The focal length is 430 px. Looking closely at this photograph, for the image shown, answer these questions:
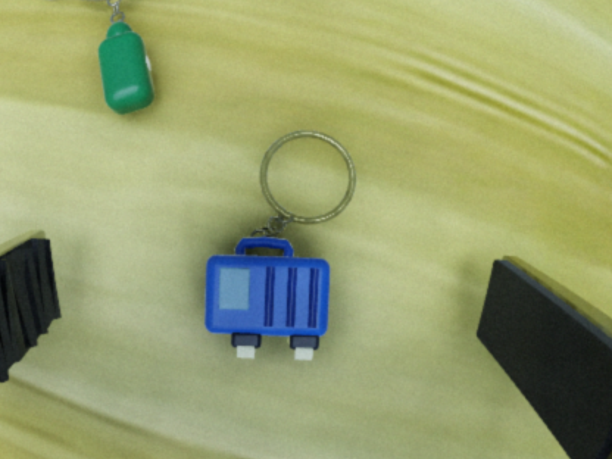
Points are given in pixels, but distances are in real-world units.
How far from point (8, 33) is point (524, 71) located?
0.553 feet

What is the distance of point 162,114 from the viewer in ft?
0.353

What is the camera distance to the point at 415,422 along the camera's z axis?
0.340 feet

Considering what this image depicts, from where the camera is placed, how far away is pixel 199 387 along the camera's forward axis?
0.099 metres

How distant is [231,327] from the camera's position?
0.307 ft

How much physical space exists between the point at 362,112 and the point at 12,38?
11.4 cm

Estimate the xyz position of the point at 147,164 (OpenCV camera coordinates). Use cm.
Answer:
(-4.1, -1.8, 10.5)

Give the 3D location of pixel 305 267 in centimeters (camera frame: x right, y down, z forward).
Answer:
(0.0, 0.8, 9.7)

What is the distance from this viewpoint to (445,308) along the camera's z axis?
10.8cm

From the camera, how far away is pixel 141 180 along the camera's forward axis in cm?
10.5

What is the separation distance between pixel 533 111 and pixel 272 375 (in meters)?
0.111

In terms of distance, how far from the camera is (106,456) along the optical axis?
9.4 cm

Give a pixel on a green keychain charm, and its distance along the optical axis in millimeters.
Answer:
[133, 89], 97 millimeters

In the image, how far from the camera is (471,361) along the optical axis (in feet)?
0.352

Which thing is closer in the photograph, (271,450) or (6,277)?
(6,277)

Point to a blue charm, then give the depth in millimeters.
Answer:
(230,296), 94 millimeters

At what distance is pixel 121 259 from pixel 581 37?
17.3 cm

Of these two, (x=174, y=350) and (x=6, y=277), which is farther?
(x=174, y=350)
